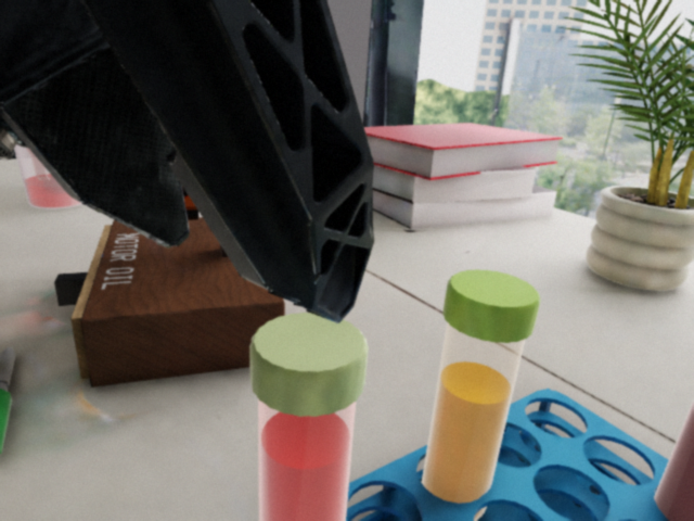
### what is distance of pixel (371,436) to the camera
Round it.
roughly 0.27m

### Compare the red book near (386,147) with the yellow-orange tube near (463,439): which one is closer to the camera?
the yellow-orange tube

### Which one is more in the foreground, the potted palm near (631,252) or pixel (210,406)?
pixel (210,406)

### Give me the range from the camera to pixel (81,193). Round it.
roughly 0.11m

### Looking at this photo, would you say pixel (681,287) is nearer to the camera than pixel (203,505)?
no

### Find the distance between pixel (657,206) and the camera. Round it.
roughly 0.45m

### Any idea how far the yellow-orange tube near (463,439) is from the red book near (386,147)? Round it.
roughly 0.47m

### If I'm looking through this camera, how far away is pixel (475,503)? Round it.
roughly 0.20m

